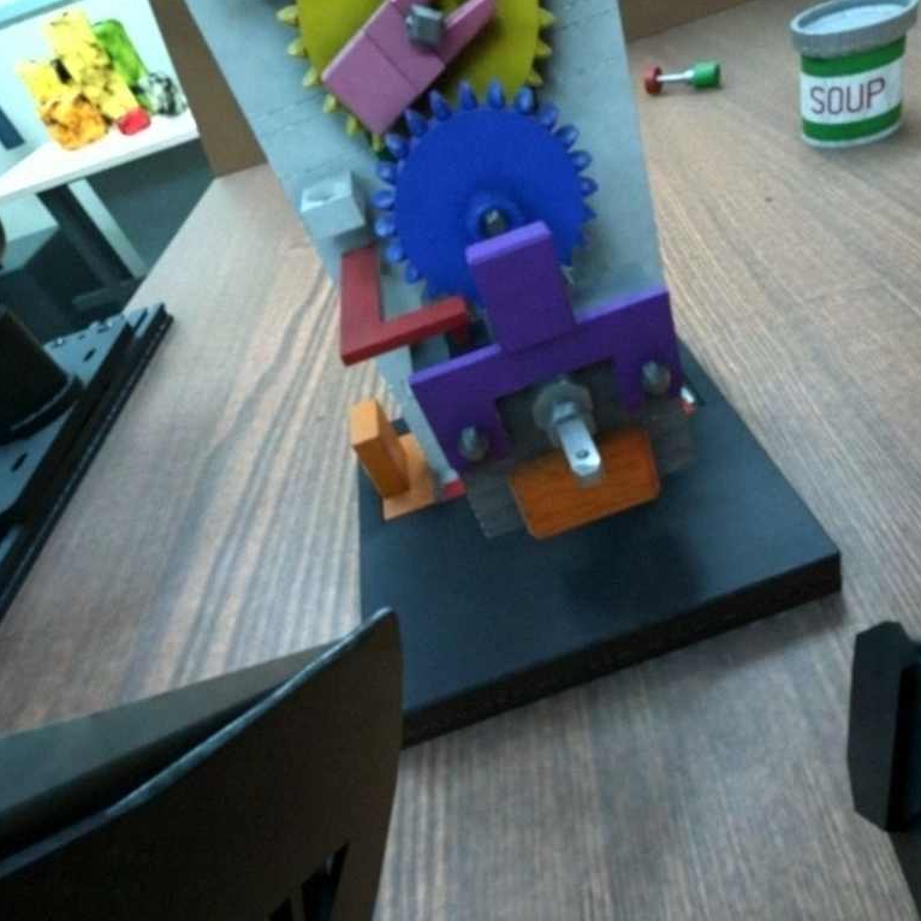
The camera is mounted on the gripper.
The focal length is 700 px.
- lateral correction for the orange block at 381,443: Left
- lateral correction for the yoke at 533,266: Left
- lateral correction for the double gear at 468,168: Left
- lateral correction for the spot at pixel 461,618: Left
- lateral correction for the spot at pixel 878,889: Right
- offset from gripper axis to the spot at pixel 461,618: 0.04m left, 0.07m down
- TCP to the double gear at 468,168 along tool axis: 0.14m
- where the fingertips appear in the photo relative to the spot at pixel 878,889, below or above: Above
